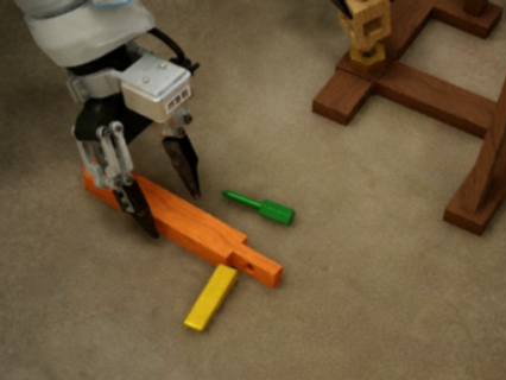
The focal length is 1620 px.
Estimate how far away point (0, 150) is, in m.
1.425
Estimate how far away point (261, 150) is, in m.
1.444
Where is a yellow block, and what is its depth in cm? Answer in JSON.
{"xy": [220, 285], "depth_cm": 132.2}
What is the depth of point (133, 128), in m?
1.308
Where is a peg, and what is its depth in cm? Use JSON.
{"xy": [285, 219], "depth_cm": 137.5}
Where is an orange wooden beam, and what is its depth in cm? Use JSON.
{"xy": [206, 234], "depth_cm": 134.8}
